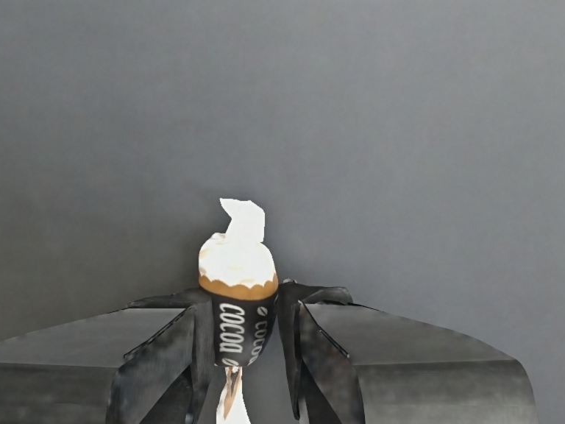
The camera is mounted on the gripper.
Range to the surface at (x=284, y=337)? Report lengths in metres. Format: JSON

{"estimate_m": 0.151}

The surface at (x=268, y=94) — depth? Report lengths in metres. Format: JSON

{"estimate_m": 0.161}

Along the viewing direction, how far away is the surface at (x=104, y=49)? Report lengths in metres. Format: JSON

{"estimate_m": 0.157}

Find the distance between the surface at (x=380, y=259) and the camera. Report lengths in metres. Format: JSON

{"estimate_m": 0.176}

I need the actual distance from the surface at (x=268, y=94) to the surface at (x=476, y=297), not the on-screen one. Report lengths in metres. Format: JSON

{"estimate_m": 0.069}

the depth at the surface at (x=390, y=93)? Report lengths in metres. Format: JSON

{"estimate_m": 0.162}

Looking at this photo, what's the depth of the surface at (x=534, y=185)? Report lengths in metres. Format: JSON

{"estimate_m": 0.170}

